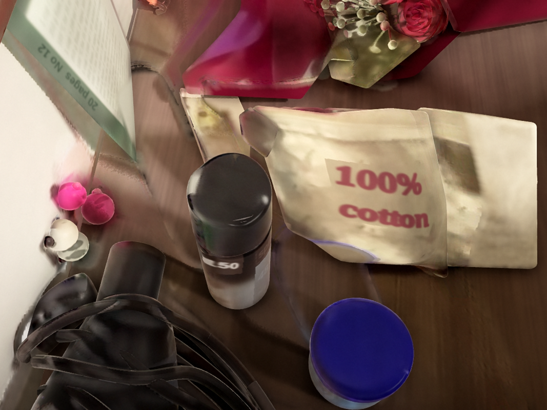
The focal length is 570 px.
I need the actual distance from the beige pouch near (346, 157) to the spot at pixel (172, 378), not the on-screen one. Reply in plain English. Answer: About 153 mm apart.
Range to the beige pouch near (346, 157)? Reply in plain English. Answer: About 318 mm.
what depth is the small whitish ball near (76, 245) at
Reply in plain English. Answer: The camera is 390 mm from the small whitish ball near (76, 245).
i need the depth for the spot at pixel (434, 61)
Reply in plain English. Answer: 496 mm from the camera.
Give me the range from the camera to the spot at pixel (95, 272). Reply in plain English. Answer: Depth: 401 mm.
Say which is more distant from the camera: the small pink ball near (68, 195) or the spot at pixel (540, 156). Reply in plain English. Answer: The spot at pixel (540, 156) is further away.
